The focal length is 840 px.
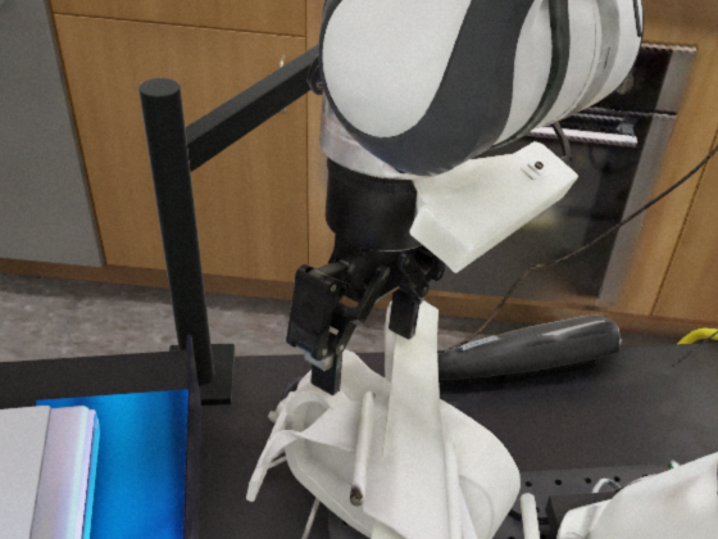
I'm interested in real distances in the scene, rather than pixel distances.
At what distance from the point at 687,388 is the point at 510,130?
50.4 cm

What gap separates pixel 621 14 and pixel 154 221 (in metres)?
1.503

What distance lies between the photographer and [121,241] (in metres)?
1.848

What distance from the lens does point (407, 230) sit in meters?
0.528

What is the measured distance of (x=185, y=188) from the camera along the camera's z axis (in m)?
0.632

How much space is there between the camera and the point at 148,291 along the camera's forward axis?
6.596ft

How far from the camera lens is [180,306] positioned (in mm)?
699

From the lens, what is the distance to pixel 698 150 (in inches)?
61.02

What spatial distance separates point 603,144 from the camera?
60.71 inches

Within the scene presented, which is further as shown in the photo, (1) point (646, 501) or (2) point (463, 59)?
(1) point (646, 501)

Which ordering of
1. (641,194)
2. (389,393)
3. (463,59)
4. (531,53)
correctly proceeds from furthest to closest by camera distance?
(641,194)
(389,393)
(531,53)
(463,59)

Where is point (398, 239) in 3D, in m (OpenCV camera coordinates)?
(0.025, -0.019, 0.530)

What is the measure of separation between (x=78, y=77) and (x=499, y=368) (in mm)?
1154

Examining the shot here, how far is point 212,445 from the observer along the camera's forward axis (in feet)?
2.350

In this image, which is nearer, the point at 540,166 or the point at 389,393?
the point at 540,166

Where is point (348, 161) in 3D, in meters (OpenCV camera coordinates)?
(-0.006, -0.064, 0.503)

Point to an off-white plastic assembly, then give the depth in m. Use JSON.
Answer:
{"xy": [418, 490], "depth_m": 0.543}

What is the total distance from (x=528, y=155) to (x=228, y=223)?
130.8cm
